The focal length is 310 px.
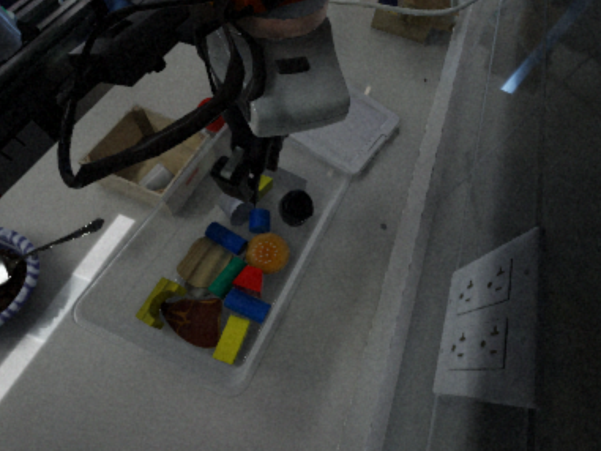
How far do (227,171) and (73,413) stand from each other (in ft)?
1.219

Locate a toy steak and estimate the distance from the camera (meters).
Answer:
[207,330], 0.440 meters

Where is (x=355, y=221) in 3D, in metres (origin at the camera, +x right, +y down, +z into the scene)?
(0.104, -0.007, 0.544)

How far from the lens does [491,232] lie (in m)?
0.258

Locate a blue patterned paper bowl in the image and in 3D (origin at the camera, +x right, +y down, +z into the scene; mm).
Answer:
[29,265], at (-343, 52, 437)

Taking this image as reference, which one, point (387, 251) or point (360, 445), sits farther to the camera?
point (387, 251)

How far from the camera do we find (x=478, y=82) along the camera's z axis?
0.465 m

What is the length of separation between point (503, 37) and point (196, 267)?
1.887ft

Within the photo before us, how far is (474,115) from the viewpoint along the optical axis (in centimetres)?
42.7

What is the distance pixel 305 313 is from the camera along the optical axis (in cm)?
47.1

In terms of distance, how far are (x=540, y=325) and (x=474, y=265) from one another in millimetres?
98

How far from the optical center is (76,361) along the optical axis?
1.402 feet

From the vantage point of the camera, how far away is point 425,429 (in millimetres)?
245

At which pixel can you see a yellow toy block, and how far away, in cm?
(234,331), 43.4 cm

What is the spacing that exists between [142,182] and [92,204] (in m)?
0.095

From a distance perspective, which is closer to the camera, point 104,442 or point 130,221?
point 104,442

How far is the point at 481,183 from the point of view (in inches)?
12.42

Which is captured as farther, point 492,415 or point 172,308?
point 172,308

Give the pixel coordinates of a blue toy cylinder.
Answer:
(250, 306)

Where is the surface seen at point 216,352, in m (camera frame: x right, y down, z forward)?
(-0.108, 0.171, 0.423)

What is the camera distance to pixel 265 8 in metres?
0.164
